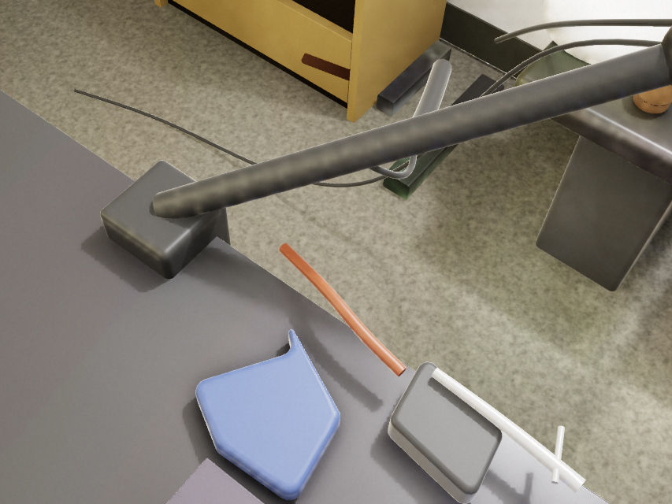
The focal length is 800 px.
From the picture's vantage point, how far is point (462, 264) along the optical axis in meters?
1.584

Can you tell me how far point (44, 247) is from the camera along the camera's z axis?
70.0 cm

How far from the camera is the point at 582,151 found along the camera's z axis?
136.0 centimetres

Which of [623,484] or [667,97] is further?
[623,484]

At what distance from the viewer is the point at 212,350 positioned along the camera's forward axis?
0.649 m

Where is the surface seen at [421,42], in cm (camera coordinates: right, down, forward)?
(19.8, -48.2, 184.7)

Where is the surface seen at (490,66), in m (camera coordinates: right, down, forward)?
(0.366, -0.440, 1.903)

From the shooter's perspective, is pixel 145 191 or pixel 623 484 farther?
pixel 623 484

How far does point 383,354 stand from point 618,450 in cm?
92.7

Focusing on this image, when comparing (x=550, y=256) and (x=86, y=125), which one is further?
(x=86, y=125)

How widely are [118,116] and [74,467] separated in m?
1.302

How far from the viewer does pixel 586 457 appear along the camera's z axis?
137.2 cm

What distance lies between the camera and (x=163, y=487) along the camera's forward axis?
0.586 m

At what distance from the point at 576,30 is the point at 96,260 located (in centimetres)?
88.2

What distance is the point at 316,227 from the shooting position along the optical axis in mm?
1622

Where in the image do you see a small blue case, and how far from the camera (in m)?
[259,413], 0.597 m

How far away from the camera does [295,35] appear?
5.641 ft

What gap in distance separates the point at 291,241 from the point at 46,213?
898mm
